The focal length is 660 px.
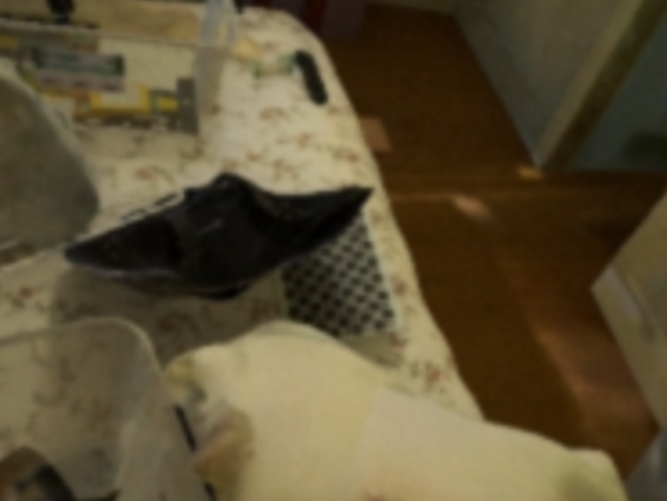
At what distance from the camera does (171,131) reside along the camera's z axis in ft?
4.589

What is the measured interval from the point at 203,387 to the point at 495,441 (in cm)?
39.4

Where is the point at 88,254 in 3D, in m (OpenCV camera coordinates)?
(-0.372, 0.008, 1.053)

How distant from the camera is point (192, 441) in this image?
2.366 feet

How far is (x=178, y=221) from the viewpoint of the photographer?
1.071 metres

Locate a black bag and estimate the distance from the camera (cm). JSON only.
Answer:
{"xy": [189, 254], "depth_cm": 97.9}

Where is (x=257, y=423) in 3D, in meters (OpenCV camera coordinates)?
(-0.083, 0.202, 0.768)

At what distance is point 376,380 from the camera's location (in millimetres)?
911

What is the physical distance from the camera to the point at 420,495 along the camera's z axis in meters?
0.742

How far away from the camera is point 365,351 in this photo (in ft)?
3.792

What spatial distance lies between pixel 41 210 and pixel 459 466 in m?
0.756

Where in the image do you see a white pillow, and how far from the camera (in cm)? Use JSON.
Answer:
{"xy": [383, 470], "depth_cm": 75.4}

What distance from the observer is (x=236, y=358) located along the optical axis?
32.77 inches

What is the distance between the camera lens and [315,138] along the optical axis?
1.471 meters
